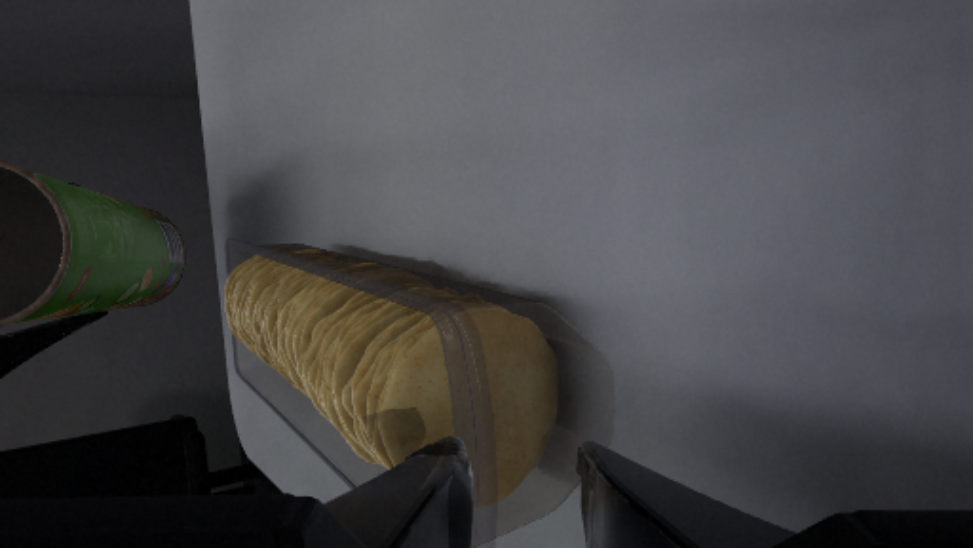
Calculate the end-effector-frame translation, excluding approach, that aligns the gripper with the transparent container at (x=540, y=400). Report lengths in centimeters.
right by 0.5 / up by 0.5
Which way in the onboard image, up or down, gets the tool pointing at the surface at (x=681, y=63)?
up
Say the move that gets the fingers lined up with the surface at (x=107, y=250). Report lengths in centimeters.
left by 18.4 / up by 1.0
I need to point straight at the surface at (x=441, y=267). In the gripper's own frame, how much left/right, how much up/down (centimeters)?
left by 2.0 / up by 1.9
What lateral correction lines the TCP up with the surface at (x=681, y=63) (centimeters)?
right by 3.0
